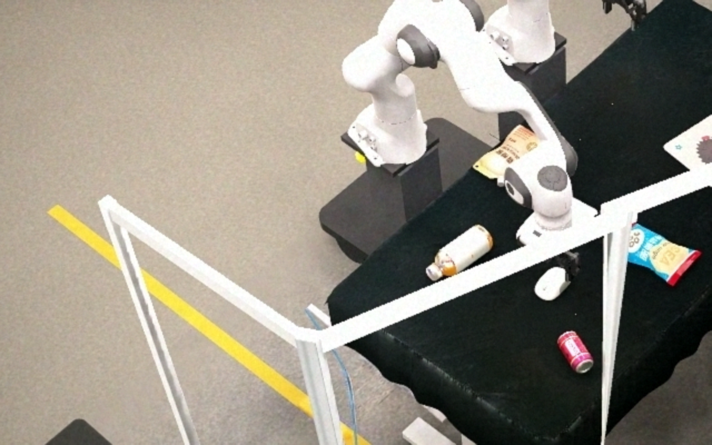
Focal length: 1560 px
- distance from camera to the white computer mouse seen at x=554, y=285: 3.75 meters
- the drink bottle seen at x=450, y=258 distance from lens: 3.79 meters
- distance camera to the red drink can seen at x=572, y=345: 3.60 meters
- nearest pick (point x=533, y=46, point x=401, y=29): point x=401, y=29
